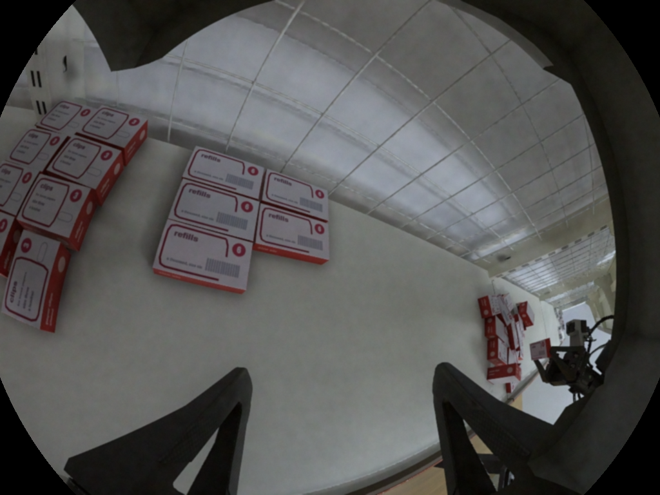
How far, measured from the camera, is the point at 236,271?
0.16 meters

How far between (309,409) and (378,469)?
4.05 inches

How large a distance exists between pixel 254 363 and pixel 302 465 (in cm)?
9.1

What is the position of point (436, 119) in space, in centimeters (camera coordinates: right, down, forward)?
(11.4, -13.7, 22.0)

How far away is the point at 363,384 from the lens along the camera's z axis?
19.1 centimetres

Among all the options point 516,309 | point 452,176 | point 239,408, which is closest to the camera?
point 239,408

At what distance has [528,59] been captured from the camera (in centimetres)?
13.0

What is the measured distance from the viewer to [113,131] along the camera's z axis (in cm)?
12.2

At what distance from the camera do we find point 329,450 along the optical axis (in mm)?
147

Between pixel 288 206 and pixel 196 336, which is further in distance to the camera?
pixel 288 206

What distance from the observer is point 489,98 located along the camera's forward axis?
185mm

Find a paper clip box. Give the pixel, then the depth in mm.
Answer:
[90,173], 104 mm

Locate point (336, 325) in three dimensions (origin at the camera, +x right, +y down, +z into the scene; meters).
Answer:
(0.006, 0.066, 0.201)

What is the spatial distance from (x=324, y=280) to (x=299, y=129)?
0.16m

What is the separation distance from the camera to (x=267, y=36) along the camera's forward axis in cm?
14.4

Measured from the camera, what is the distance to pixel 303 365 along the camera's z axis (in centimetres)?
17.0

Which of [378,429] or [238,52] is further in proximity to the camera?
[378,429]

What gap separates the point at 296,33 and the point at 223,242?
178 millimetres

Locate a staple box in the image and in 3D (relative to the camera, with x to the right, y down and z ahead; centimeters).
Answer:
[199, 247], at (-8.7, 0.0, 14.8)
